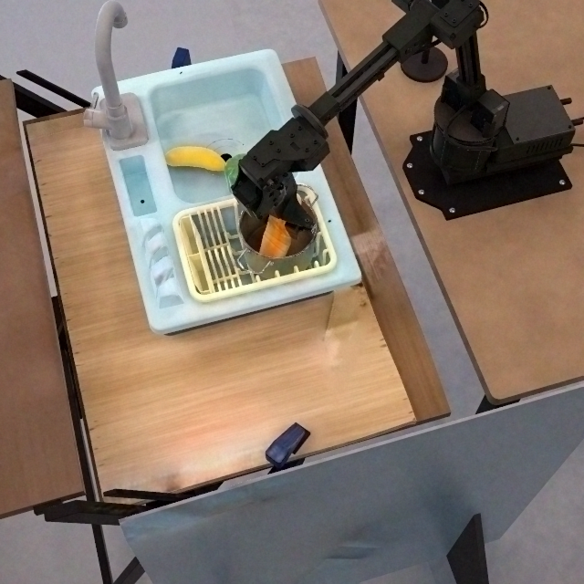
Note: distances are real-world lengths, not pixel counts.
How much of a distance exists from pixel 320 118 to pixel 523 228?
0.479m

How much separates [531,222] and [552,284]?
0.105 m

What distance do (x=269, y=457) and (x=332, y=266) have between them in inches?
9.53

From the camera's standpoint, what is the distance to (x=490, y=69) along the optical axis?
1.491 m

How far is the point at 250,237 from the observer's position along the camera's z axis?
3.963ft

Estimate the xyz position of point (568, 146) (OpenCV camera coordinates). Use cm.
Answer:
(39.8, -21.0, 133.8)

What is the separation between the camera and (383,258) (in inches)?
49.42

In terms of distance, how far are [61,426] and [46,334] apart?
119 millimetres

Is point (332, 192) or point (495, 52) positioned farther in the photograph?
point (495, 52)

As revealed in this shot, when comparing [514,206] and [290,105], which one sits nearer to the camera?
[290,105]

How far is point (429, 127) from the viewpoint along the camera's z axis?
143.5cm

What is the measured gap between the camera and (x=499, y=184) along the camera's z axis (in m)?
1.377

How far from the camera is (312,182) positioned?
119.8 cm

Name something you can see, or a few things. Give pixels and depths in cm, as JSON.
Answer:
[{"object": "banana", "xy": [200, 155], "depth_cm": 125.7}, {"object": "faucet spout", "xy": [99, 118], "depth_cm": 119.5}, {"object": "yellow dish rack", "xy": [189, 229], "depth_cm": 118.4}]

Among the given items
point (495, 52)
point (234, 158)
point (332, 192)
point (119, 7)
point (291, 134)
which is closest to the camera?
point (291, 134)

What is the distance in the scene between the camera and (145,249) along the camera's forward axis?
3.768 feet

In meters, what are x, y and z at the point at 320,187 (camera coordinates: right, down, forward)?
(0.037, -0.135, 1.195)

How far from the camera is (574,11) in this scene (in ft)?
5.095
